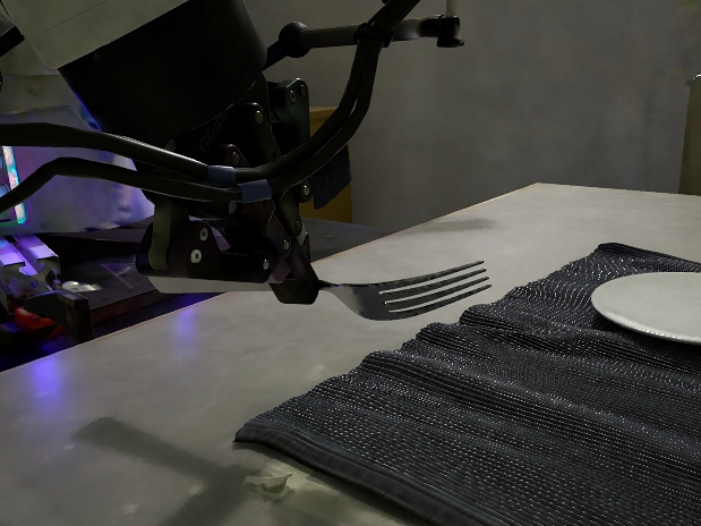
**What's the additional depth of the white plate at pixel (633, 296) compared with the fork at pixel (357, 302)? Answer in centimetres.**
16 centimeters

**Now determine: the spot at pixel (393, 179) or the spot at pixel (597, 305), which is farther from the camera?**
the spot at pixel (393, 179)

**Say the depth of the spot at pixel (142, 217). Answer in centimetres.**
70 centimeters

